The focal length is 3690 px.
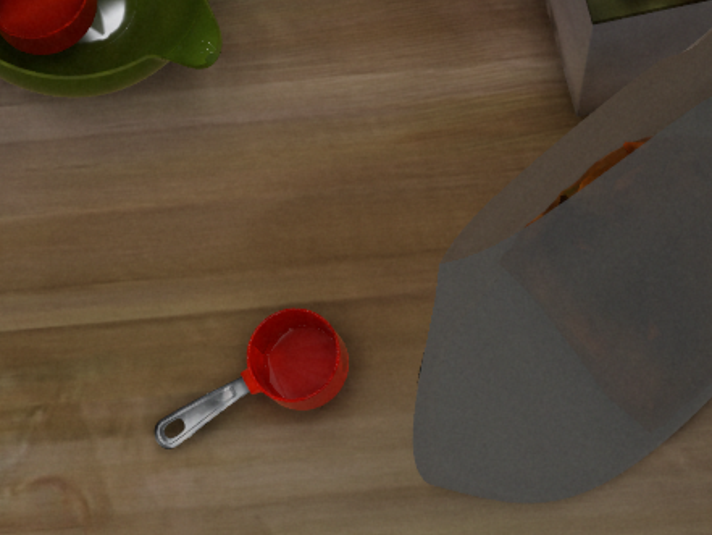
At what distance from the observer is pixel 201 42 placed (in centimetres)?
237.9

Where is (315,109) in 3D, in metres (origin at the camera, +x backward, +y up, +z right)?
(-2.442, 0.105, -0.027)

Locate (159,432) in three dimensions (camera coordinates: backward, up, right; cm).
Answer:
(-235.6, -10.5, -12.6)

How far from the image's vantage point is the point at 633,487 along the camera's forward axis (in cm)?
235.0

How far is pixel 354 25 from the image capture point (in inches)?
97.04

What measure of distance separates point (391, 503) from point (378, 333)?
0.115m

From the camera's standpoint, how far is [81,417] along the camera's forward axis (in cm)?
236.3

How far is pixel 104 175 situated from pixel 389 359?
8.94 inches

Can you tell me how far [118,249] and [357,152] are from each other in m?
0.171

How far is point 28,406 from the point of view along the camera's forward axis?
7.760ft

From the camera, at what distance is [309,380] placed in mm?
2364

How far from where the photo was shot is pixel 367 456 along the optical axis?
2.355 meters

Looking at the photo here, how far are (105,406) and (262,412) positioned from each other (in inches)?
3.97

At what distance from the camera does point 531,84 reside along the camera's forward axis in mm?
2450

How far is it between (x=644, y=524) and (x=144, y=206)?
38.8 centimetres

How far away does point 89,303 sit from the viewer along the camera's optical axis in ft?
7.846

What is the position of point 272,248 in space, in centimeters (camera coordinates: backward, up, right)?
(-240.6, 1.3, -5.5)

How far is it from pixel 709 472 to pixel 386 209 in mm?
274
